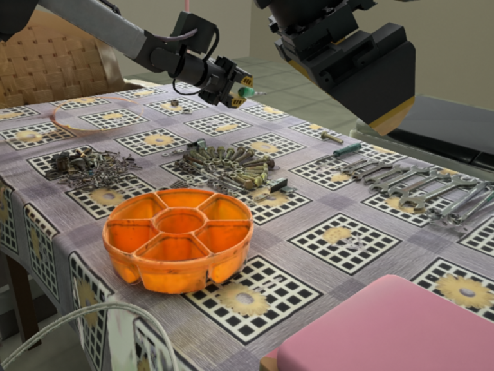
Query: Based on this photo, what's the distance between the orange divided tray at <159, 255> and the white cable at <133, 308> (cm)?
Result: 8.3cm
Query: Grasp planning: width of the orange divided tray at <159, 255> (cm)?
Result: 18.8cm
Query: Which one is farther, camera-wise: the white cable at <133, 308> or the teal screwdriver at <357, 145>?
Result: the teal screwdriver
